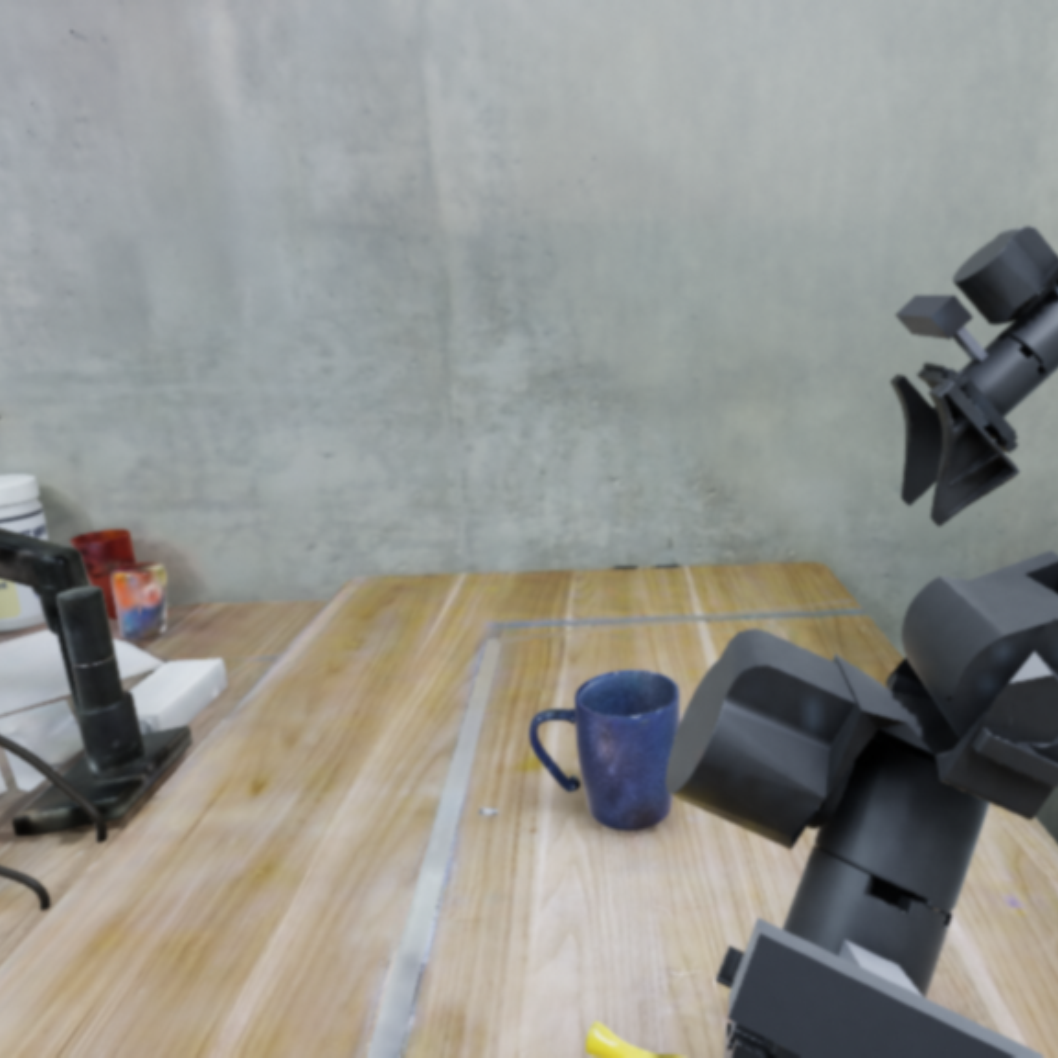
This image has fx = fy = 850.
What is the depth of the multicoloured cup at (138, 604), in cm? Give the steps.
Physical size ≈ 10.8 cm
Endpoints: (138, 562), (138, 638)
Size in the image = 638 - 562 = 76 px
Depth = focal length × physical size / size in the image = 850 × 10.8 / 76 = 120.8 cm
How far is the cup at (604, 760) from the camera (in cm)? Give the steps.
Physical size ≈ 11.9 cm
Endpoints: (604, 674), (604, 826)
Size in the image = 826 - 674 = 152 px
Depth = focal length × physical size / size in the image = 850 × 11.9 / 152 = 66.5 cm
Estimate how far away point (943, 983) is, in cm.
51.6
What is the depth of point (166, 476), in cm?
128.5
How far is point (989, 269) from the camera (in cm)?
70.7
